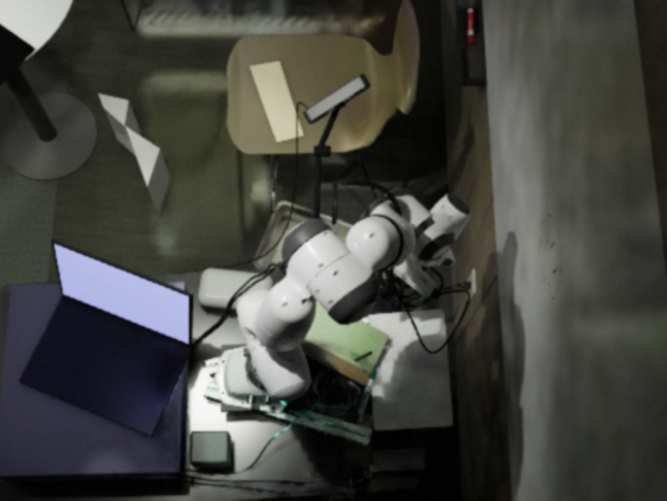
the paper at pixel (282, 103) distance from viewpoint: 295 cm
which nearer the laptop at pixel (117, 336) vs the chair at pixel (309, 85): The laptop
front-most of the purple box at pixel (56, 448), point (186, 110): The purple box at pixel (56, 448)
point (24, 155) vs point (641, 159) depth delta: 220 cm
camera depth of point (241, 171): 371 cm
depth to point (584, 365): 181 cm
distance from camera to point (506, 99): 257 cm
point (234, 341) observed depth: 251 cm
